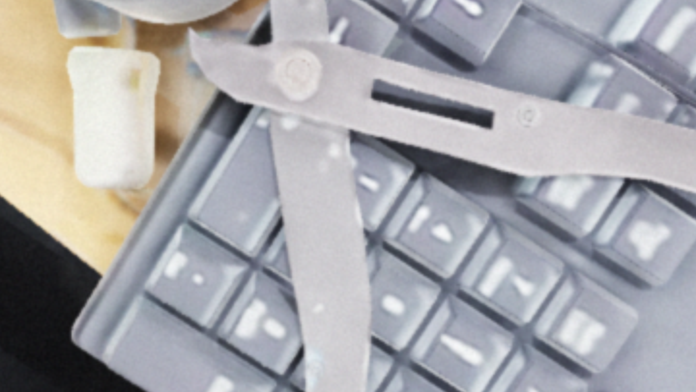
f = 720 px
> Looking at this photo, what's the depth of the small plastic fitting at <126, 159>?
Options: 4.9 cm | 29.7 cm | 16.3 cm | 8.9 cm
16.3 cm
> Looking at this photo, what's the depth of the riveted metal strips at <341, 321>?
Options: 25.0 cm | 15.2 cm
15.2 cm
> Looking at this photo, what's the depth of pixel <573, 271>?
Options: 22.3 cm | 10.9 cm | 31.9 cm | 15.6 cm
15.6 cm
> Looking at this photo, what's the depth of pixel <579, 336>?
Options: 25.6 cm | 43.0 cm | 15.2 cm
15.2 cm
